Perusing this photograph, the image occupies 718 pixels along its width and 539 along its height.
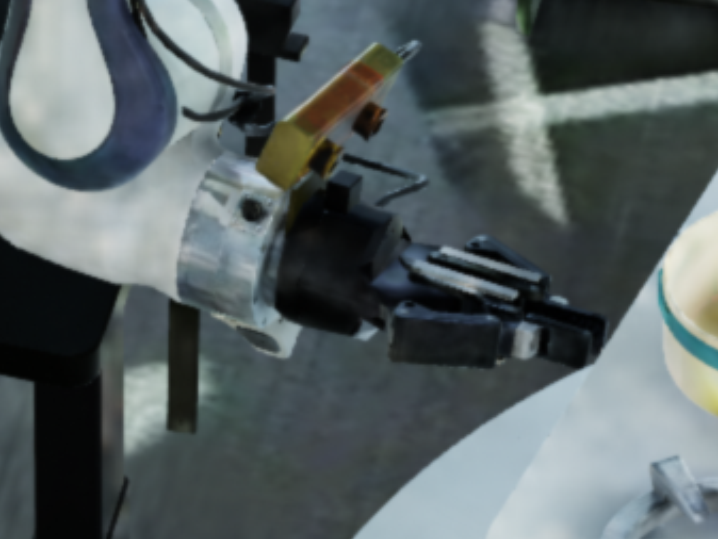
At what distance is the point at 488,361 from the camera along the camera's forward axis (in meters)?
4.607

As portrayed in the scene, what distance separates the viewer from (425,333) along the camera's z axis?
15.074 ft

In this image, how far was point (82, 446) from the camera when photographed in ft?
17.690

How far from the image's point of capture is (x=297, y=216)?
15.244ft

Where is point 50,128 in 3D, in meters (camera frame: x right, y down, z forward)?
(-0.164, -0.075, 4.565)

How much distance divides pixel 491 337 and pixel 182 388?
2.165ft

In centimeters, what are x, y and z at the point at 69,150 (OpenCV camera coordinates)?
(-15.4, -6.3, 456.7)

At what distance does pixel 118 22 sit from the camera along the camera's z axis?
4.555 metres

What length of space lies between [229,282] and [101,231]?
7.7cm

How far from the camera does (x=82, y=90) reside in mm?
4555

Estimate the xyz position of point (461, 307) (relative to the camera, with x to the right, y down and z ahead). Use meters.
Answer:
(0.055, 0.021, 4.633)

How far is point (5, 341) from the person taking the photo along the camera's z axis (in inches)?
196.45

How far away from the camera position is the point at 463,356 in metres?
4.604

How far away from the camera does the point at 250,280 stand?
15.233ft
